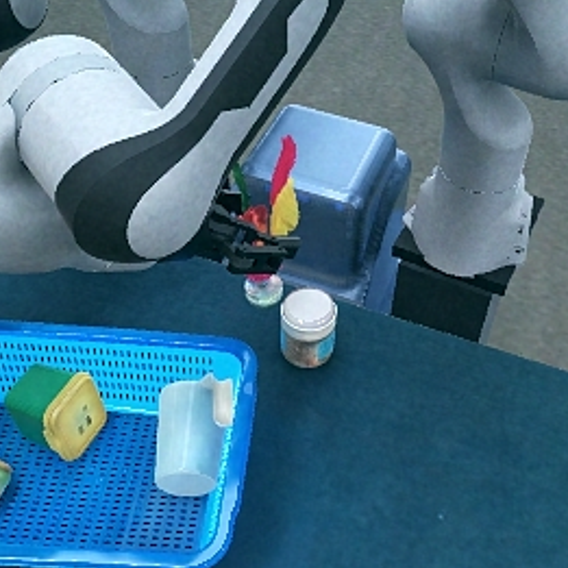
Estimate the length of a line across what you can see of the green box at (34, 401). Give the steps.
Actual size ≈ 8.4 cm
Edges: (24, 436), (46, 365)
Apparent size = √((46 - 24)² + (436 - 365)²) = 74 px
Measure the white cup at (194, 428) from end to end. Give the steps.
Actual size ≈ 12.2 cm
Edges: (190, 495), (197, 381)
Apparent size = √((197 - 190)² + (495 - 381)²) = 114 px
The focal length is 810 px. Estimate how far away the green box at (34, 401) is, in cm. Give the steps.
Depth = focal length × actual size / apparent size = 810 × 8.4 / 74 = 91.9 cm
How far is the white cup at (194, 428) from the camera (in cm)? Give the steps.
Depth = focal length × actual size / apparent size = 810 × 12.2 / 114 = 86.7 cm
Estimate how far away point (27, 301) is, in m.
1.052
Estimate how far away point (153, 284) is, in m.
1.090
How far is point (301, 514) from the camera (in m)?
0.889
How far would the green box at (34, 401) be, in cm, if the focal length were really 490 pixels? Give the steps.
Depth = focal length × actual size / apparent size = 490 × 8.4 / 74 = 55.6 cm
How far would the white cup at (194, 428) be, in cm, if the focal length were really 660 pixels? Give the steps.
Depth = focal length × actual size / apparent size = 660 × 12.2 / 114 = 70.6 cm
